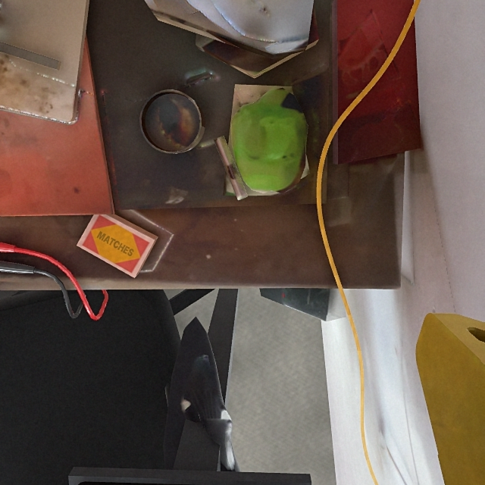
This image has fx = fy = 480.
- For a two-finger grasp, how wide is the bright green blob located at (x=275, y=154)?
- 5.4 centimeters
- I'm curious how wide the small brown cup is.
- 4.4 centimeters
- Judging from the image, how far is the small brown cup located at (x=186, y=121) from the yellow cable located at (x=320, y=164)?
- 9.8 centimeters
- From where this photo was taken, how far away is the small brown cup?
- 33.4 centimeters
